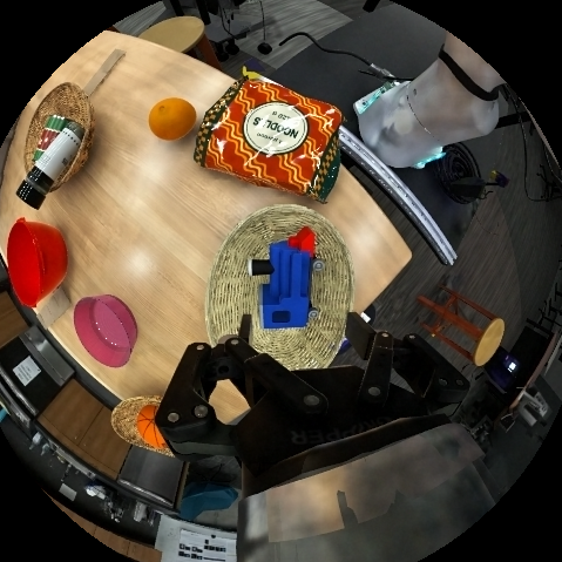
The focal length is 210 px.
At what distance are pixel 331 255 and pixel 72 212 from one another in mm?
403

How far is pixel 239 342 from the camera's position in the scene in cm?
11.0

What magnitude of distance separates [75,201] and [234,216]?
27.6 cm

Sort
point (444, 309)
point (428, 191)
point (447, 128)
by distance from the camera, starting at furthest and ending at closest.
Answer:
point (444, 309) > point (428, 191) > point (447, 128)

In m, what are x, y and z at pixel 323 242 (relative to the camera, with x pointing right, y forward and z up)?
(0.047, 0.232, 0.043)

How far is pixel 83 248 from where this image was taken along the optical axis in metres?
0.231

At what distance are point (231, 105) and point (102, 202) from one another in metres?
0.224

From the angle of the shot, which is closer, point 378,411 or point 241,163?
point 378,411

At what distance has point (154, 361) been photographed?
294 millimetres

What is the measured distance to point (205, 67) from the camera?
179 mm

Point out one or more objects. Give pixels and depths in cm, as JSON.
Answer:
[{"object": "orange red noodle packet", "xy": [238, 123], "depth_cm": 18.2}, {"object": "orange fruit", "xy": [170, 121], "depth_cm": 16.3}, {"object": "red bowl", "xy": [48, 270], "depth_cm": 17.6}, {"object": "stool", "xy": [493, 336], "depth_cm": 80.4}, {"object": "pink bowl", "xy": [101, 326], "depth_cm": 26.5}]

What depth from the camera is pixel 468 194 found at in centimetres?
29.0

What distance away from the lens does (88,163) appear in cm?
19.6

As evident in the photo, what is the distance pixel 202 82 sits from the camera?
7.39 inches

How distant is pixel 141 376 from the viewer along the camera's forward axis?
0.301 metres

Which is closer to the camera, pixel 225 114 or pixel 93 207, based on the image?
pixel 225 114

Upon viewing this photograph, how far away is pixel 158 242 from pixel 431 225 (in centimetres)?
49.9

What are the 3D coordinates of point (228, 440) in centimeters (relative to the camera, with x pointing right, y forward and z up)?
(-1.9, 5.9, -5.7)
